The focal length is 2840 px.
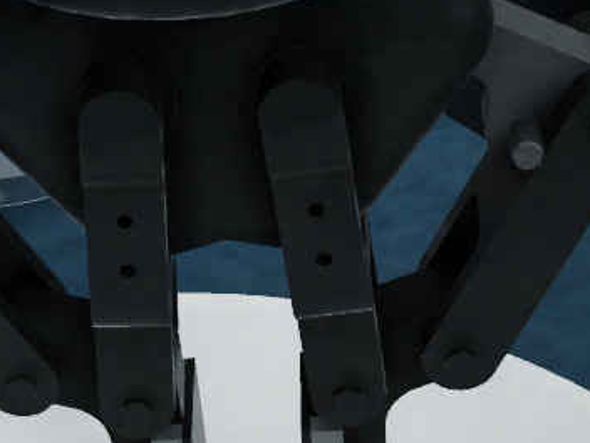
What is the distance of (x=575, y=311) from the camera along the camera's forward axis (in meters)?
0.60

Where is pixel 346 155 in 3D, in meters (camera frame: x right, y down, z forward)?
(0.007, -0.010, 0.416)

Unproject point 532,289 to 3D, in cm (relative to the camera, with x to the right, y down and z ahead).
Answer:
(3.6, 1.0, 43.9)

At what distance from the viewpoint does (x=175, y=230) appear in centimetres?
43.4

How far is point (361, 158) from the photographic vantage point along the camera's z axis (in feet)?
1.40

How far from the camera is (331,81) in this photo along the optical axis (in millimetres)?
413

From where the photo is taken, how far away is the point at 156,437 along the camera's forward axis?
0.46 metres

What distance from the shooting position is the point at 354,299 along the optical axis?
1.422ft

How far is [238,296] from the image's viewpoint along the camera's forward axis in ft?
1.84

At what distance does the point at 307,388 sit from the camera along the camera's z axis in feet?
1.52

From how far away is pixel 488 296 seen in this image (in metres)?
0.44
